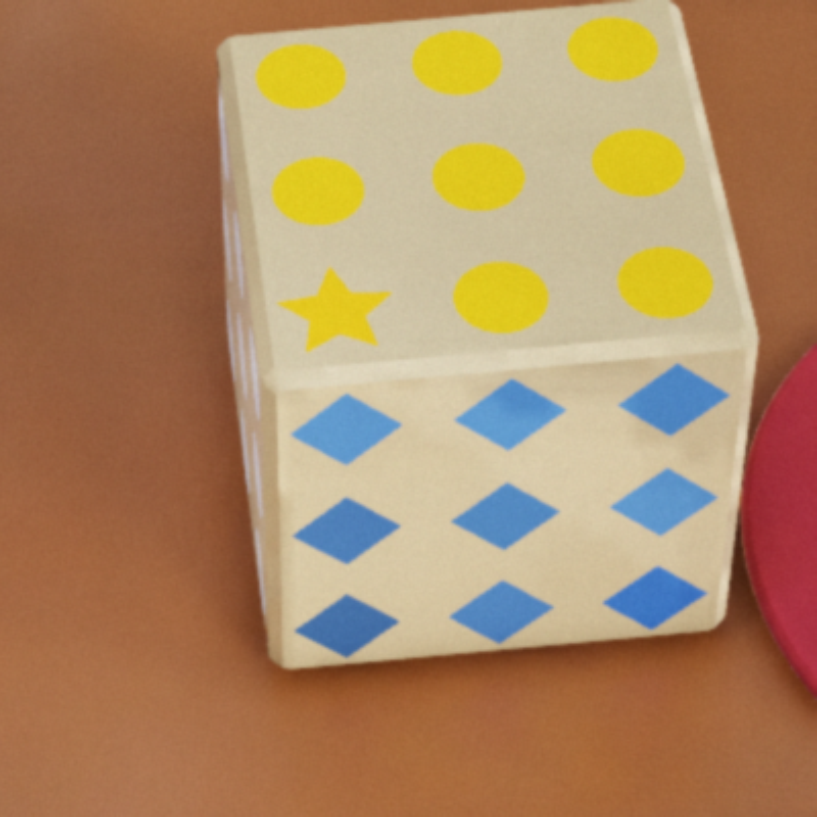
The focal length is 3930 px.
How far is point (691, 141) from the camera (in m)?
0.447
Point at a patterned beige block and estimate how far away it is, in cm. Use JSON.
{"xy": [481, 366], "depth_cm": 42.9}
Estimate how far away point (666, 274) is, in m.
0.435
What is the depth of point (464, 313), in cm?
43.2
